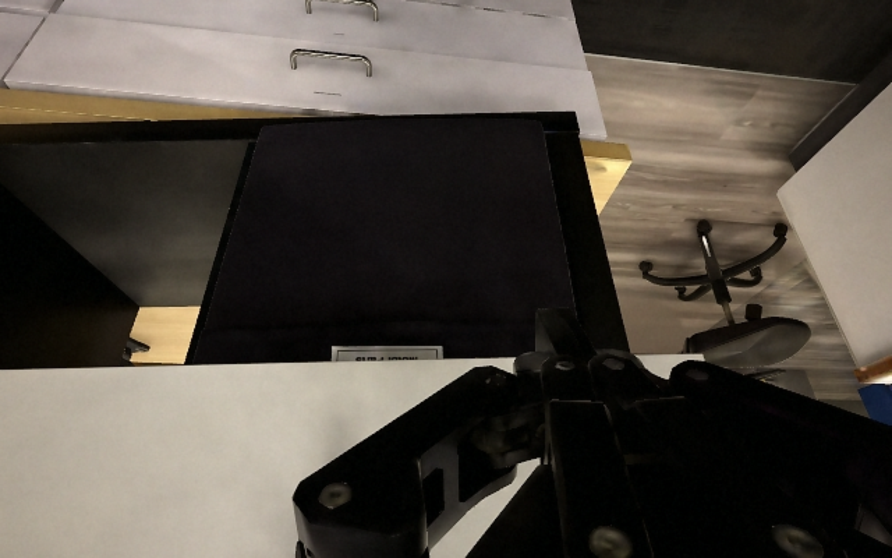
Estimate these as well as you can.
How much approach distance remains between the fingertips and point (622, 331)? about 24.0 centimetres
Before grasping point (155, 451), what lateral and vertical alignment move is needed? left: 15.8 centimetres, down: 6.1 centimetres
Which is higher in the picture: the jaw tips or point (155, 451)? the jaw tips
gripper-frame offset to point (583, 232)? right: 10.0 centimetres, down: 4.4 centimetres, forward: 32.7 centimetres
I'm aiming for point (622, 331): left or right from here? right
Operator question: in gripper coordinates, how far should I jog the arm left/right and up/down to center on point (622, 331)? right: 11.8 centimetres, down: 11.2 centimetres
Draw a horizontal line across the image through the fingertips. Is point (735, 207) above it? yes
